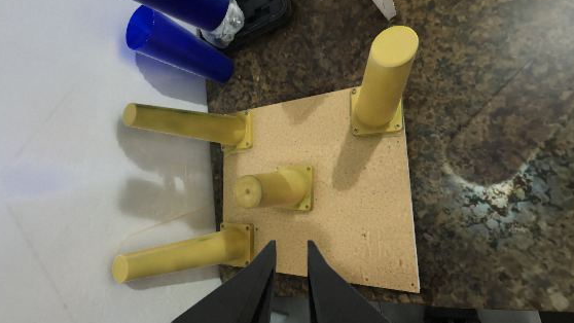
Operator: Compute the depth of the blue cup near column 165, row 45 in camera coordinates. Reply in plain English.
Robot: It's about 35.1 centimetres away.
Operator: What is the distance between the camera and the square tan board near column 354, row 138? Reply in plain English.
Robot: The depth is 32.6 centimetres.
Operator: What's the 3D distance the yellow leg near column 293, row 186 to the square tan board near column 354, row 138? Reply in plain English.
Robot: About 10.6 centimetres.
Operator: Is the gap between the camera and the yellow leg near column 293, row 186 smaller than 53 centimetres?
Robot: yes
